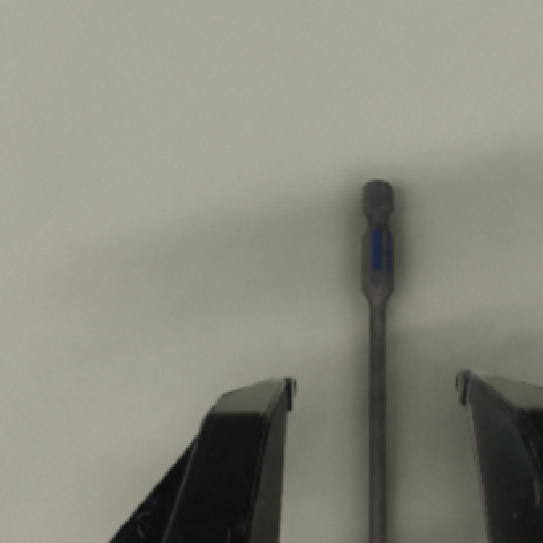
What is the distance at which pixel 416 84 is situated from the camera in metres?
0.158

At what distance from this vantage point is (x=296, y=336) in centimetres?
14.4

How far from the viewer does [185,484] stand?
65 millimetres

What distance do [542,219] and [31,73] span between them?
0.425ft

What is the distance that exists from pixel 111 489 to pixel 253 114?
0.294ft

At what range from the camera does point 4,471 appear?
14.2 cm

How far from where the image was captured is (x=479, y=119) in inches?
6.05

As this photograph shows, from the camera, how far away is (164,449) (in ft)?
0.459

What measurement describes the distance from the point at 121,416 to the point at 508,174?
0.103m

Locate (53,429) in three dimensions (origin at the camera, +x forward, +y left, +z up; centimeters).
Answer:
(14.3, 4.5, -3.3)

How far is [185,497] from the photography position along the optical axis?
2.50 inches

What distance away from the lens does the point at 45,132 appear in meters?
0.163

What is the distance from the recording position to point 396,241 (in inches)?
5.80

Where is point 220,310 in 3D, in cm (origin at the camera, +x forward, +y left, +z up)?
(14.7, 1.1, -0.9)

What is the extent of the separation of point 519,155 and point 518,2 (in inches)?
1.73

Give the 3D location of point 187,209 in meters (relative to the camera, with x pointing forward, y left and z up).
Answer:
(0.154, 0.019, 0.015)
